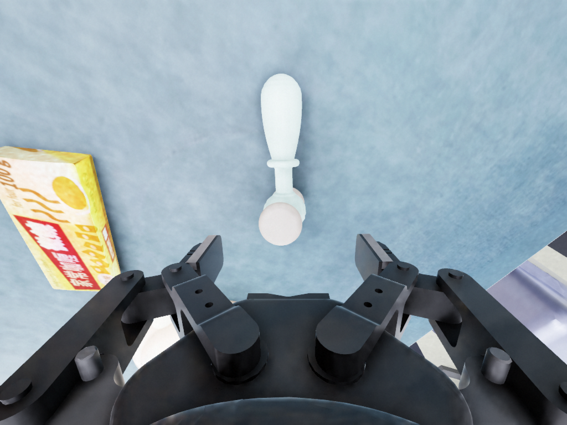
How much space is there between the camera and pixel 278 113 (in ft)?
0.559

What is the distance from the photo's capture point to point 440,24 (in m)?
0.175

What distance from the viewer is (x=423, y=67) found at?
0.189m

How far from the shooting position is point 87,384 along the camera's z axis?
6.3 cm

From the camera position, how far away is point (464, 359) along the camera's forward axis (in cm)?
7.9

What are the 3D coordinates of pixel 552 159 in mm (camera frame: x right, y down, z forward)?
(272, -53, 236)

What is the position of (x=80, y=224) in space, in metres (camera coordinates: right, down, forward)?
(-0.189, 0.012, 0.217)

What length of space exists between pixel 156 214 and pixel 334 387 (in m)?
0.242

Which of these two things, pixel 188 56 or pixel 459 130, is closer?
pixel 188 56

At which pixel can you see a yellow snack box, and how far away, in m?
[51,184], 0.196 m

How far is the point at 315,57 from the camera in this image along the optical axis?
182mm

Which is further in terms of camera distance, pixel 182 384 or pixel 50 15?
pixel 50 15

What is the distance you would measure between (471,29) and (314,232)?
21.4 cm

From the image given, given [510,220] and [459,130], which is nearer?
[459,130]

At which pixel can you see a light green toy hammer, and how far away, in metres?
[286, 98], 0.168 metres

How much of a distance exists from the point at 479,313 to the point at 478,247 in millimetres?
283

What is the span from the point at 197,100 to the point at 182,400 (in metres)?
0.200

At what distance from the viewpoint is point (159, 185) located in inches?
9.00

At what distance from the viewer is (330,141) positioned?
0.707 ft
